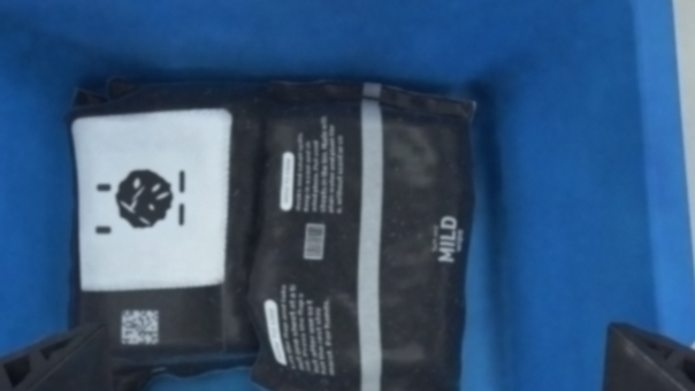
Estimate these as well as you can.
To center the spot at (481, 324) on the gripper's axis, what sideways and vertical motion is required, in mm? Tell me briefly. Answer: Shift 51 millimeters right and 48 millimeters down.
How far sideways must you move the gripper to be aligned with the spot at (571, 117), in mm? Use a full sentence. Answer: I need to move sideways to line up with the spot at (571, 117), and the move is 69 millimeters right.
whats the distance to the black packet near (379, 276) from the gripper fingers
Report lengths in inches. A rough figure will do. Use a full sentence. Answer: The straight-line distance between the gripper tips and the black packet near (379, 276) is 3 inches.
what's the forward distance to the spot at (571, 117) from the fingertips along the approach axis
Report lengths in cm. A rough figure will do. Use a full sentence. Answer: Ignoring sideways offset, the spot at (571, 117) is ahead of the fingertips along the gripper's pointing direction by 6 centimeters.
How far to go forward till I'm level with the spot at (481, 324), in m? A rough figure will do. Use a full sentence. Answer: In the pointing direction, the distance still to close between the jaws and the spot at (481, 324) is 0.09 meters.
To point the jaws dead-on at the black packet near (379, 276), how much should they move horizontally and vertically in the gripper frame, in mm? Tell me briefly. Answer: Move the gripper 6 millimeters right and 14 millimeters down.
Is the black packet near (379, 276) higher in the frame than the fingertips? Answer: Yes.
